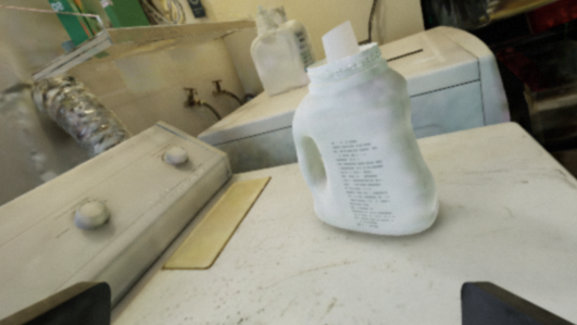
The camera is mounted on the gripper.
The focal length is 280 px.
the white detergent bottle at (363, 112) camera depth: 23.5 cm
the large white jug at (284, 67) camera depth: 85.3 cm
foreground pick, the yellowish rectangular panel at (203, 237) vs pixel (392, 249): pixel (392, 249)
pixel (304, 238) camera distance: 34.6 cm
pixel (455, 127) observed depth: 52.2 cm
